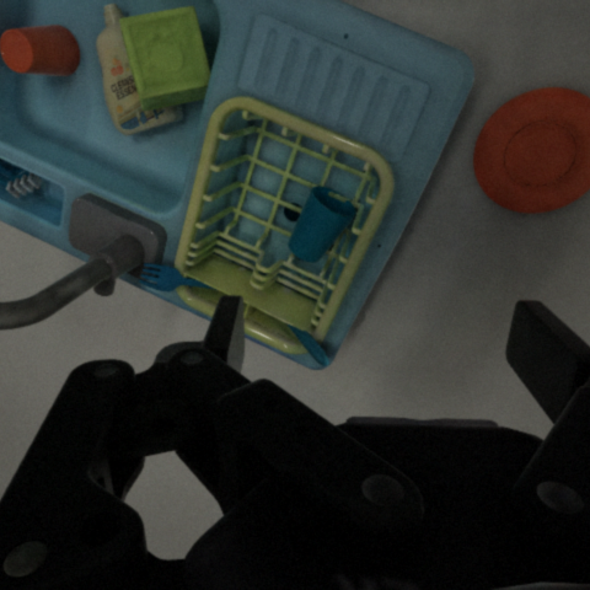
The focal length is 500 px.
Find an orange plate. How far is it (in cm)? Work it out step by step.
Pixel: (551, 137)
Opposite edges: (516, 97), (569, 203)
Size in the image = sqrt((569 - 516)^2 + (203 - 97)^2) = 119 px
Real size ≈ 9.6 cm
Depth = focal length * real size / size in the image = 500 * 9.6 / 119 = 40.3 cm
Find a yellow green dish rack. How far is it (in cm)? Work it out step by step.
Pixel: (258, 302)
Opposite edges: (193, 188), (360, 263)
Size in the image = sqrt((360 - 193)^2 + (263 - 188)^2) = 183 px
Real size ≈ 14.0 cm
Depth = focal length * real size / size in the image = 500 * 14.0 / 183 = 38.3 cm
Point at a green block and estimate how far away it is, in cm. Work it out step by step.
Pixel: (169, 49)
Opposite edges: (156, 12), (178, 104)
Size in the image = sqrt((178 - 156)^2 + (104 - 12)^2) = 95 px
Real size ≈ 6.9 cm
Depth = focal length * real size / size in the image = 500 * 6.9 / 95 = 36.3 cm
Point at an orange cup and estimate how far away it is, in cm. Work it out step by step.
Pixel: (47, 42)
Opposite edges: (0, 50), (79, 50)
Size in the image = 79 - 0 = 79 px
Real size ≈ 6.3 cm
Depth = focal length * real size / size in the image = 500 * 6.3 / 79 = 39.9 cm
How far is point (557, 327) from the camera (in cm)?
13.3
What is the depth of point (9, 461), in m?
0.81
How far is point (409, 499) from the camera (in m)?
0.07
